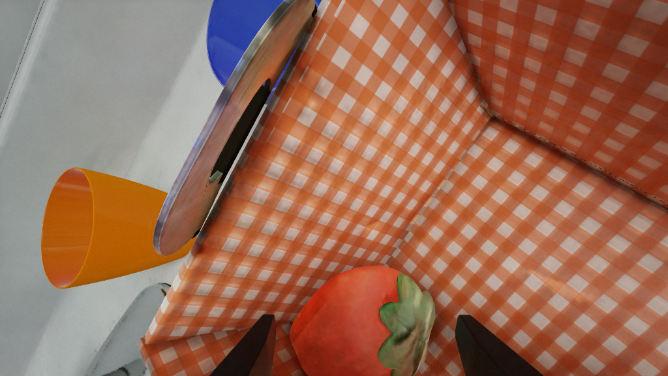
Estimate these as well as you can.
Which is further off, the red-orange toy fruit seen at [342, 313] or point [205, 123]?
the red-orange toy fruit seen at [342, 313]

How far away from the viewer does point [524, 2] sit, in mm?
92 millimeters

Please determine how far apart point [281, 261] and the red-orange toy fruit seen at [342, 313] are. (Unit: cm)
3.2 centimeters

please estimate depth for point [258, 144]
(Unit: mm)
107 millimeters

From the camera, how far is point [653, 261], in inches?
4.8 inches

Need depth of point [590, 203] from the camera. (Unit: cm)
13.3 centimeters

